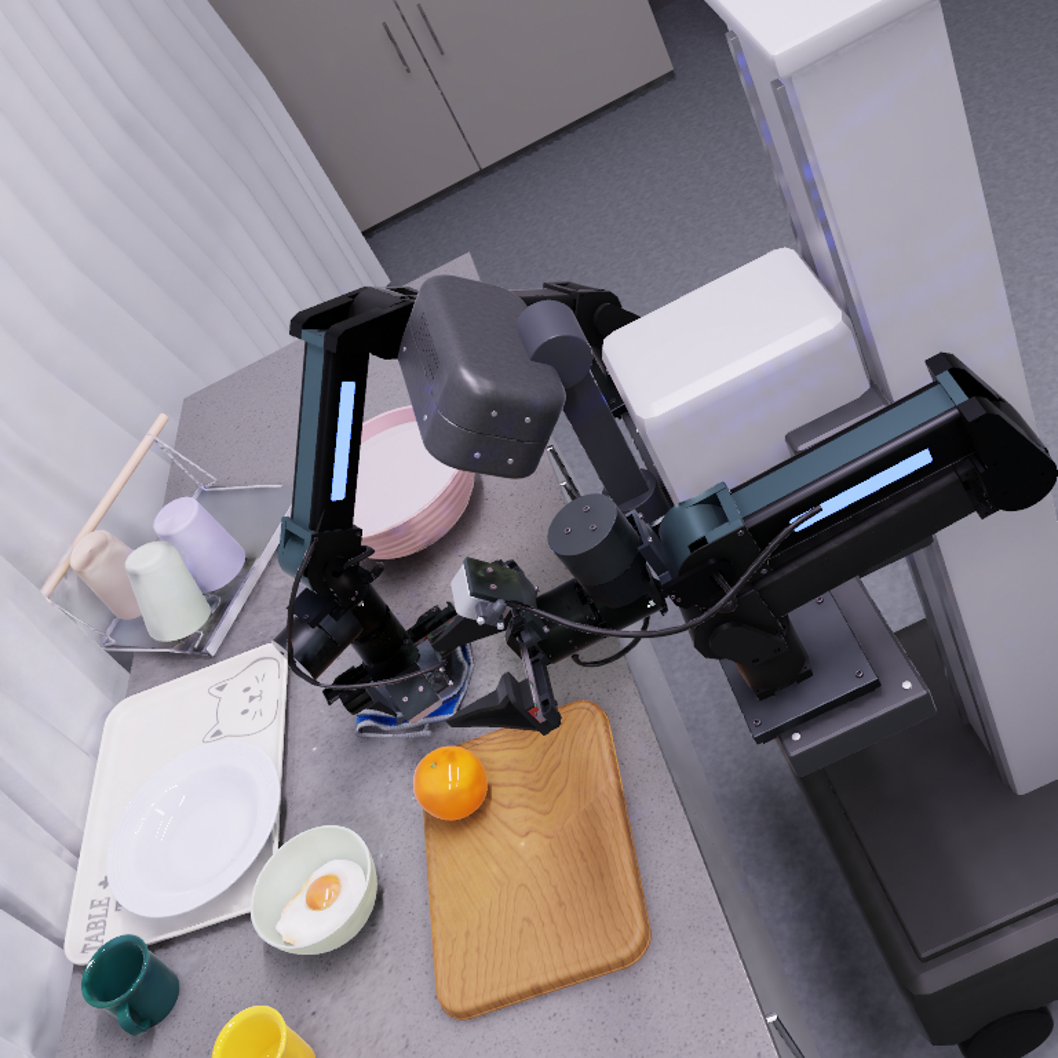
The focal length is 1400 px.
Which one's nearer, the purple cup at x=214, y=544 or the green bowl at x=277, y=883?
The green bowl is in front.

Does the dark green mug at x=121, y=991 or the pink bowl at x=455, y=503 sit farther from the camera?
Probably the pink bowl.

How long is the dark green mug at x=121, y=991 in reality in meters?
Best guess, 0.10 m.

